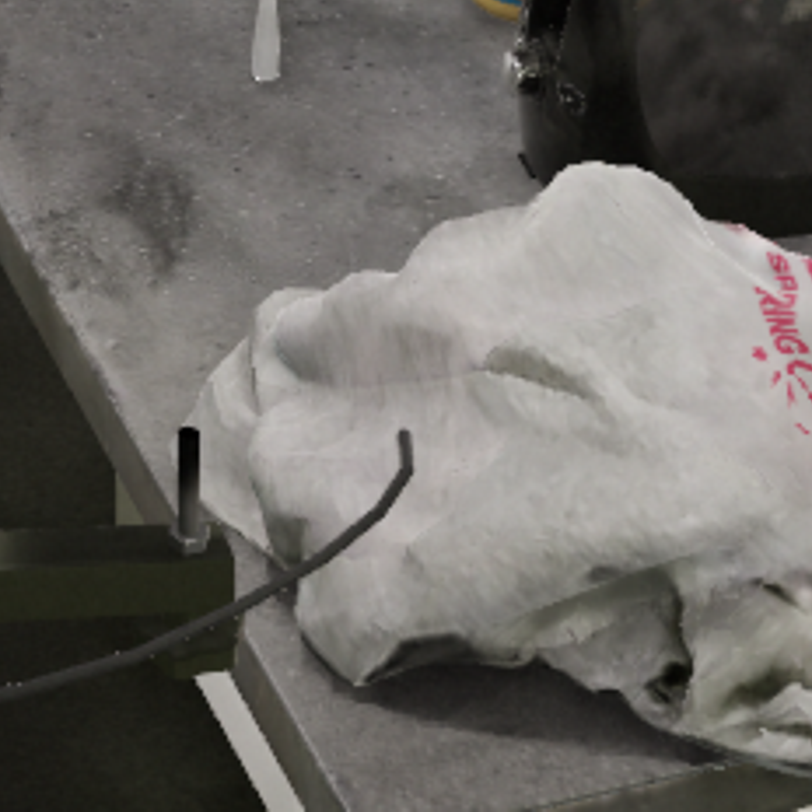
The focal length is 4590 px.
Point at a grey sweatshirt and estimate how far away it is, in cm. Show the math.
Pixel: (579, 379)
Edge pixels: (584, 689), (684, 199)
Size in pixels = √((684 − 584)² + (689 − 199)²) = 500 px
Actual size ≈ 20.9 cm
Depth = focal length × actual size ÷ size in pixels = 4590 × 20.9 ÷ 500 = 191.9 cm
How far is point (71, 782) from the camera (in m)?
3.331
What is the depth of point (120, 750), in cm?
336.3
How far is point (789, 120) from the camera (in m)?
2.176
